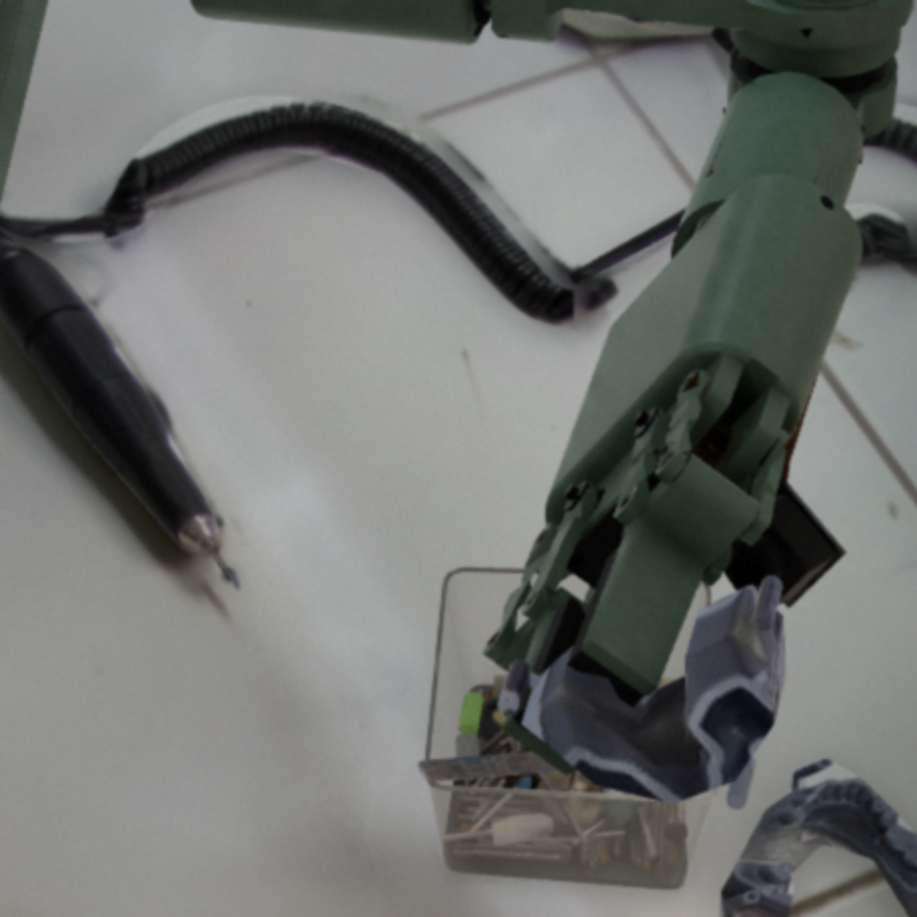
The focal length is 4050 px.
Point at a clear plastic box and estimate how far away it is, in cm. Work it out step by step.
Position in the image: (578, 844)
Edge pixels: (437, 831), (699, 839)
Apparent size = sqrt((699 - 437)^2 + (839 - 831)^2) = 262 px
Physical size: about 8.9 cm
Depth = focal length * physical size / apparent size = 4050 * 8.9 / 262 = 137.6 cm
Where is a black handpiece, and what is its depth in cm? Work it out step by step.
Position in the image: (48, 316)
Edge pixels: (81, 432), (143, 389)
Apparent size = sqrt((143 - 81)^2 + (432 - 389)^2) = 75 px
Physical size: about 2.8 cm
Depth = focal length * physical size / apparent size = 4050 * 2.8 / 75 = 151.2 cm
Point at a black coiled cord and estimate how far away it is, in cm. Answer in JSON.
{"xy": [266, 122], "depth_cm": 158.9}
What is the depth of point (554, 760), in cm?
109.1
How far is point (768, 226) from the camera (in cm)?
118.5
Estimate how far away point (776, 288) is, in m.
1.164
